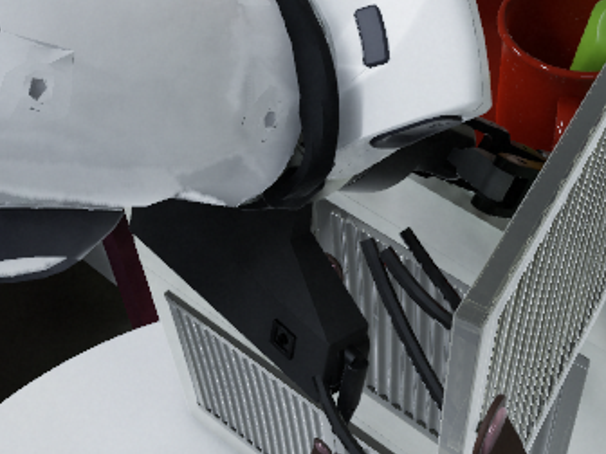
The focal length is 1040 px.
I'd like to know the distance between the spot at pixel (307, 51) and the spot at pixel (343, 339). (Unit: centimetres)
Around 11.5 cm.

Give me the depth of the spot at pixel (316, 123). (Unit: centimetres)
34.2 cm.

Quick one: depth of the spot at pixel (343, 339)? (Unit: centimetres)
39.7 cm.

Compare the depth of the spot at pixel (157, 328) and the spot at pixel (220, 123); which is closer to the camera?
That's the spot at pixel (220, 123).

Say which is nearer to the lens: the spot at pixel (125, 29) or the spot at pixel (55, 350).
It's the spot at pixel (125, 29).

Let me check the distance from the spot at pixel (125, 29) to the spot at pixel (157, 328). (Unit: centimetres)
It comes to 94.5 cm.

